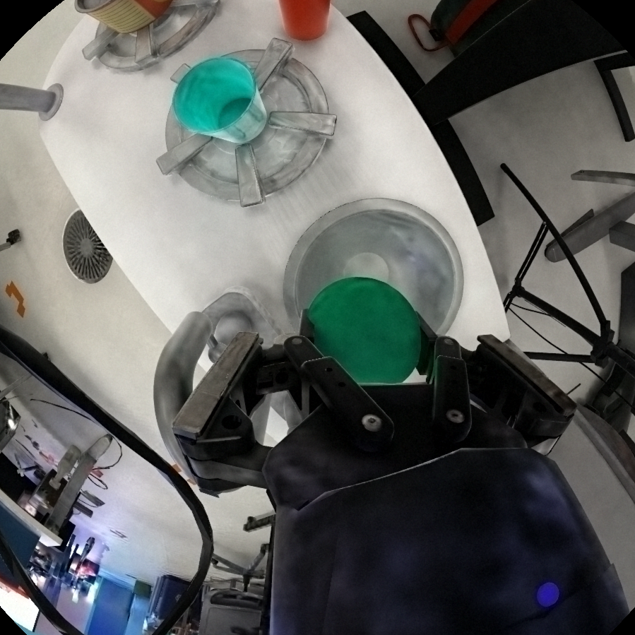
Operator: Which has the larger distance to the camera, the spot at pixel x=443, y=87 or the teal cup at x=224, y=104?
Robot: the spot at pixel x=443, y=87
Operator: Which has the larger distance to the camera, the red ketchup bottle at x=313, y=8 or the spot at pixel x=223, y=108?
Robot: the spot at pixel x=223, y=108
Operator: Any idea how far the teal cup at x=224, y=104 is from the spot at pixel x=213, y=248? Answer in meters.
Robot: 0.121 m
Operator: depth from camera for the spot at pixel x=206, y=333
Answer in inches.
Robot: 6.0 in
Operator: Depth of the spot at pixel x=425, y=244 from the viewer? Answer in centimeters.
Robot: 25.7 cm
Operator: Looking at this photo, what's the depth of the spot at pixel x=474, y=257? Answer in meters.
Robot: 0.235 m
